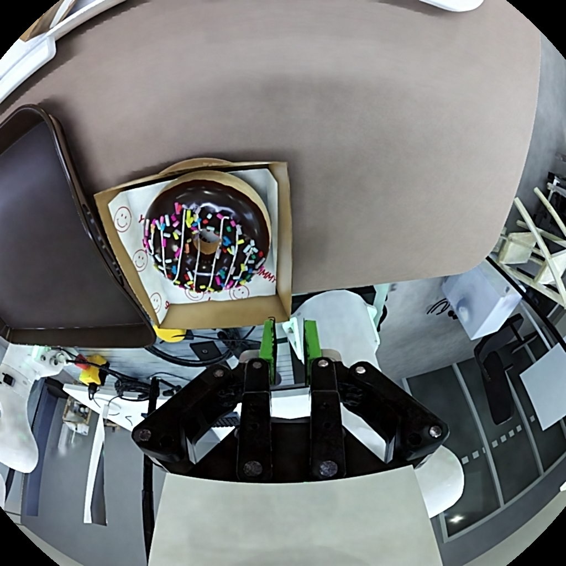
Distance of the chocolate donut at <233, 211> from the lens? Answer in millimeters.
~144 mm
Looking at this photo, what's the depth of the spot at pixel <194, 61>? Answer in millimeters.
~103 mm
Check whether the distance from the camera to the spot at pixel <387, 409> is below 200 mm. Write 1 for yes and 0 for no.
1
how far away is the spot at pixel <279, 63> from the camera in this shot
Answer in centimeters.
~11.2 cm
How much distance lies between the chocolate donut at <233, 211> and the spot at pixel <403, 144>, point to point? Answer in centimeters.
~13.5 cm
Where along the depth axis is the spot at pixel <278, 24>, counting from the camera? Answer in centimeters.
~9.1 cm
